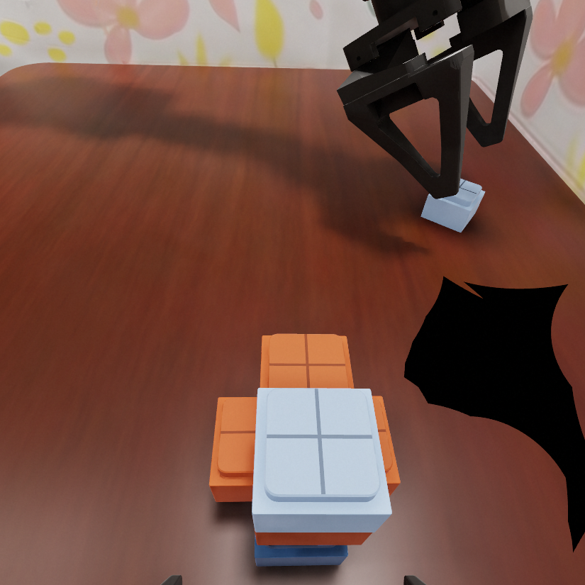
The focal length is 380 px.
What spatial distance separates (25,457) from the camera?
16.4cm

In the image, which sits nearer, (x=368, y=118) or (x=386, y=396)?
(x=386, y=396)

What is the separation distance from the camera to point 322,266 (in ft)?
0.830

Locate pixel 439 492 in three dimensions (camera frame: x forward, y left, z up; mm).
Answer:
(161, -62, -84)

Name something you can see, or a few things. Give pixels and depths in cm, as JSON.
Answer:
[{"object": "light blue square brick", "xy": [328, 486], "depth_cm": 8.5}]

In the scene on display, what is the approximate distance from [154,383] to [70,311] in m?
0.075

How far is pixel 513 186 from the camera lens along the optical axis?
0.329 m

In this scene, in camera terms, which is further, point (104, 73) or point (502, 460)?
point (104, 73)

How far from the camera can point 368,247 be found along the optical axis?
0.268 metres

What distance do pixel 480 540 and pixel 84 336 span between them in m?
0.210

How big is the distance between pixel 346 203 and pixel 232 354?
0.162m

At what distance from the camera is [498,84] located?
0.266 m

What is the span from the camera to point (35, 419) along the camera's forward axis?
0.175 m

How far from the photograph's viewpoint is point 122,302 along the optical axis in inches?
8.88

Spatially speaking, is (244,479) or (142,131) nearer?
(244,479)

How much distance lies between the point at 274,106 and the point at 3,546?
1.409 ft

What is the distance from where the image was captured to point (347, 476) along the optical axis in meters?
0.087

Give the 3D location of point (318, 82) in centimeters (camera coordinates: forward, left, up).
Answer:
(48.3, -3.2, 26.4)
